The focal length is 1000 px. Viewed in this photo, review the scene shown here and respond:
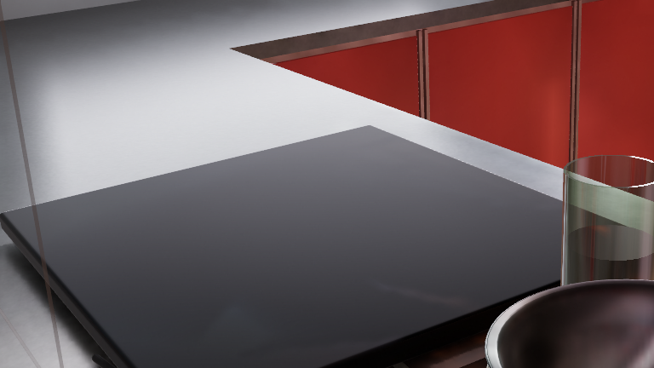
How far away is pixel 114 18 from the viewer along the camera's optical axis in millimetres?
2046

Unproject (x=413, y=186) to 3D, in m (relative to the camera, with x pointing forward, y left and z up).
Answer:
(0.935, -0.081, -0.002)

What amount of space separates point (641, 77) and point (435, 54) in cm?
60.1

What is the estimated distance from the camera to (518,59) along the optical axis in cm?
206.8

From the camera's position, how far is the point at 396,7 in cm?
197.1

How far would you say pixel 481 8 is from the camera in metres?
1.967

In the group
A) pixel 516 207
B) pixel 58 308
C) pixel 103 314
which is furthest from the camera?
pixel 516 207

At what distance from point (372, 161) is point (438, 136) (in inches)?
7.31

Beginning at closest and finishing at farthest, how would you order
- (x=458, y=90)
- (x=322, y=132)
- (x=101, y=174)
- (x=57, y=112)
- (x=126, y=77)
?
1. (x=101, y=174)
2. (x=322, y=132)
3. (x=57, y=112)
4. (x=126, y=77)
5. (x=458, y=90)

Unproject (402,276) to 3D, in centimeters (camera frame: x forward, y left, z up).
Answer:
(75.4, -5.7, -7.0)

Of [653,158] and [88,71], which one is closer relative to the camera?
[88,71]

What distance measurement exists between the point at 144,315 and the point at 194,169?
1.052 ft

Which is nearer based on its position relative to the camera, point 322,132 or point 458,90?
point 322,132

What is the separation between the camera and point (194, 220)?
88.8 cm

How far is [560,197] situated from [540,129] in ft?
3.994

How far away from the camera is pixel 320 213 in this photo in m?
0.885

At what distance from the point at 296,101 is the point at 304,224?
1.683ft

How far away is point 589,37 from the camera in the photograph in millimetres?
2158

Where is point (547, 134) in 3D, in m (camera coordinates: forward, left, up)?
(2.171, -0.481, 0.108)

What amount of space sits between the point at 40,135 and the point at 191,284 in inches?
23.40

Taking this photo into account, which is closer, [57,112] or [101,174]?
[101,174]

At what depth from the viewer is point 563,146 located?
2.205m

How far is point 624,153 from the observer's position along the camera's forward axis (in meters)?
2.317
